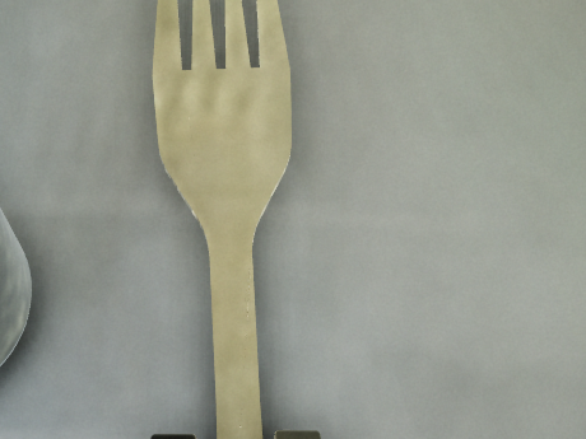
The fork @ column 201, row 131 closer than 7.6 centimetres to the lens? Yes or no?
no
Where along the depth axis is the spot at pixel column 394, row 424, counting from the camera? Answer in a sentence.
The image puts the spot at pixel column 394, row 424 at a depth of 16.8 centimetres.
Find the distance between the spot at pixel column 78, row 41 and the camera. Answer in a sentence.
The z-distance from the camera to the spot at pixel column 78, row 41 is 20.0 centimetres.
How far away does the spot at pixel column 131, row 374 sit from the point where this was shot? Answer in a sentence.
The camera is separated from the spot at pixel column 131, row 374 by 16.9 centimetres.
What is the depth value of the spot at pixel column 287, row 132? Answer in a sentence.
The camera's distance to the spot at pixel column 287, row 132 comes out to 16.0 centimetres.
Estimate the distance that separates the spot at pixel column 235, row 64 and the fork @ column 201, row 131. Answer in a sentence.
The spot at pixel column 235, row 64 and the fork @ column 201, row 131 sit about 1.6 centimetres from each other.
